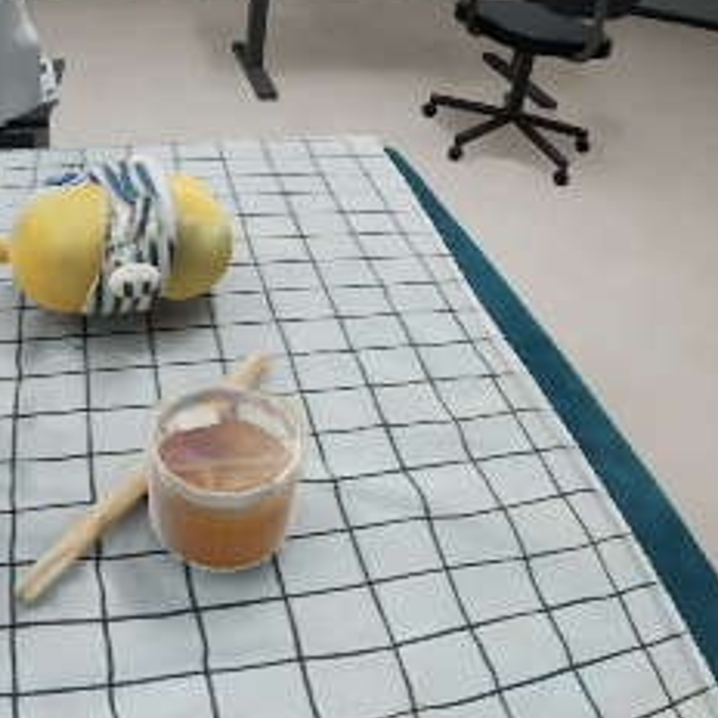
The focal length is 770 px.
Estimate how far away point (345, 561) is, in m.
0.410
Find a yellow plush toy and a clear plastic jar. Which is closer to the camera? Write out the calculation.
Yellow plush toy: pixel (94, 236), depth: about 50.0 cm
Clear plastic jar: pixel (196, 527), depth: about 37.3 cm
Compare the depths: 37.3 < 50.0
Answer: clear plastic jar
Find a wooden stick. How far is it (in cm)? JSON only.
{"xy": [116, 509], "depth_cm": 40.7}
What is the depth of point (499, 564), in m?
0.414
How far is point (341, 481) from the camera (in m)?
0.456
